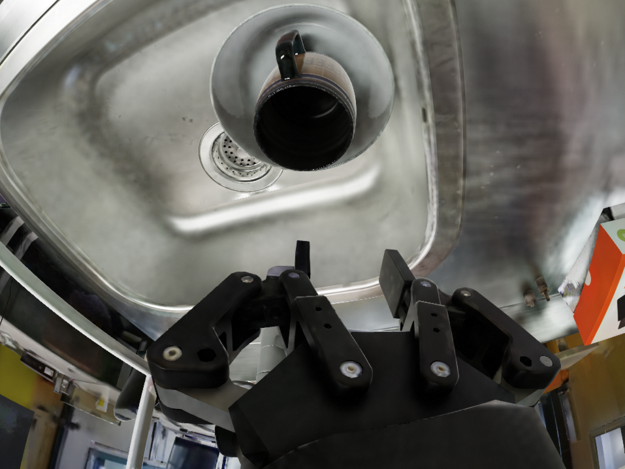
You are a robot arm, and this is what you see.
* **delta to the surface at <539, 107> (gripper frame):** 16 centimetres right, 11 centimetres up, 5 centimetres forward
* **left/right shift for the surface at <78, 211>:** 31 centimetres left
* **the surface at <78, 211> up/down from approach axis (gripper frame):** 2 centimetres down
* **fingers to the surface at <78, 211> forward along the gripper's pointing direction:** 17 centimetres
